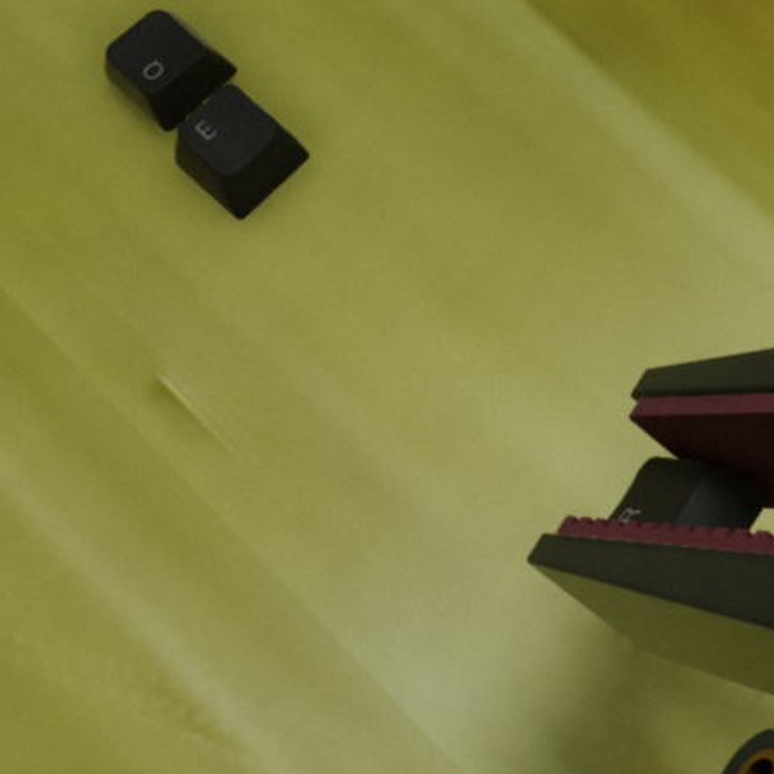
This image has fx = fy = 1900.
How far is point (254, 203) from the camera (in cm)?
33.8
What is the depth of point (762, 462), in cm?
23.8
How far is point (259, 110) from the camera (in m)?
0.335
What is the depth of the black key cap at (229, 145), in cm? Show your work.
Physical span ≈ 1.9 cm
Edges: (195, 111), (274, 190)
Span in the image = sqrt((274 - 195)^2 + (190 - 111)^2) = 112 px
Distance = focal length * physical span / span in the image = 1900 * 1.9 / 112 = 32.2 cm
